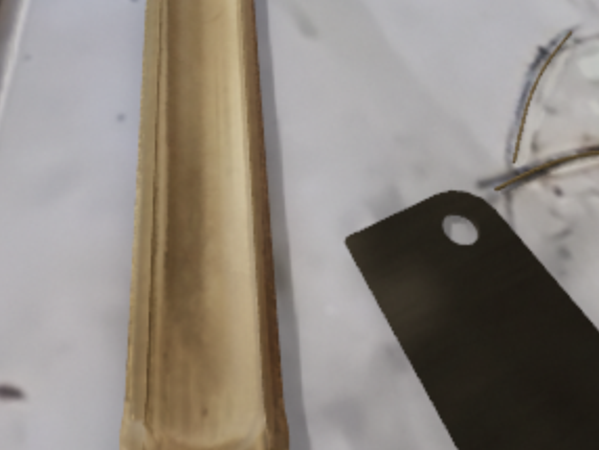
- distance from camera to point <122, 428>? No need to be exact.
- 14 cm, roughly.
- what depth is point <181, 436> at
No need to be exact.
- I'd say 14 cm.
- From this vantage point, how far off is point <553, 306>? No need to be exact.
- Somewhere near 17 cm.
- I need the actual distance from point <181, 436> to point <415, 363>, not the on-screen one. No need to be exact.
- Approximately 6 cm.
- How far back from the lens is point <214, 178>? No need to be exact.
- Roughly 17 cm from the viewpoint.
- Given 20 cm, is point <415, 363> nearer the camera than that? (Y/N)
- Y
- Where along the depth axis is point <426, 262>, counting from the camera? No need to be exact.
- Around 17 cm.
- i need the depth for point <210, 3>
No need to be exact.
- Its depth is about 20 cm.
